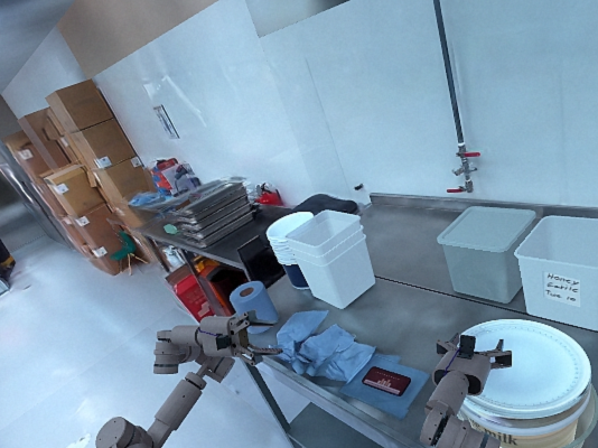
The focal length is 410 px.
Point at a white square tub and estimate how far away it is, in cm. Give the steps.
Pixel: (558, 271)
Opposite edges: (560, 322), (577, 217)
Size in pixels = √((577 - 560)² + (322 - 217)²) = 106 px
Actual size ≈ 32.2 cm
Distance from the camera = focal length × actual size / size in pixels = 410 × 32.2 / 106 = 124.5 cm
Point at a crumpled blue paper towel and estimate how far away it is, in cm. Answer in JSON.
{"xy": [302, 327], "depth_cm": 162.6}
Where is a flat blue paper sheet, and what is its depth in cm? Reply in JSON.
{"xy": [376, 399], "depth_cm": 121.9}
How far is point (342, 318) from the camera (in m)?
1.601
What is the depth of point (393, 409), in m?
1.170
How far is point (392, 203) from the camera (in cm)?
229.9
